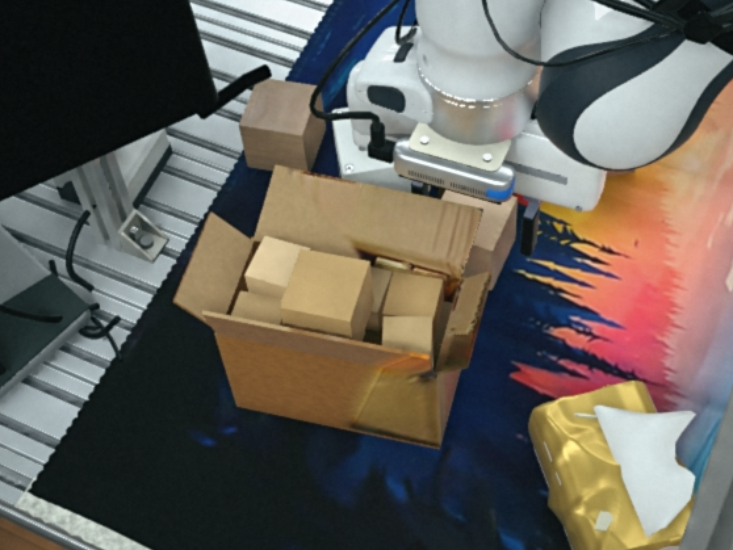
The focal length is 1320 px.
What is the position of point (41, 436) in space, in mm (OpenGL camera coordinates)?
(-264, -131, -1074)

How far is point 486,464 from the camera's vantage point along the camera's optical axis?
1.024 metres

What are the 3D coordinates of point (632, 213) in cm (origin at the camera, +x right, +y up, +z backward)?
(23.1, 5.4, -114.9)

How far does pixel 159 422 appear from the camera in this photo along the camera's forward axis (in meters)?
1.064

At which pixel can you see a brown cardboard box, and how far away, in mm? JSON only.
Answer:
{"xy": [317, 389], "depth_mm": 1003}

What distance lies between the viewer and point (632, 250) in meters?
1.127

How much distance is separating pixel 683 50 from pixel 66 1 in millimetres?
388

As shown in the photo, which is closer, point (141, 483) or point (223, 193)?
point (141, 483)

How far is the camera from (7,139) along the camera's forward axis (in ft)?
3.022

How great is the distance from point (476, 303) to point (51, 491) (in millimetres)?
367

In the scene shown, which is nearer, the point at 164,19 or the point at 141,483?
the point at 164,19

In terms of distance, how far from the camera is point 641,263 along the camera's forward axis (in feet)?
3.671

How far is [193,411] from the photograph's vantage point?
1067 mm

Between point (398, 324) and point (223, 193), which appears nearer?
point (398, 324)

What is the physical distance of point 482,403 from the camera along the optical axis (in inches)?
41.48

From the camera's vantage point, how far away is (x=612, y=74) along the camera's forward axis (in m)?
0.785

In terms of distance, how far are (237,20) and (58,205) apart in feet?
0.880

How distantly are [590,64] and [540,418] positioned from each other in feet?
1.003
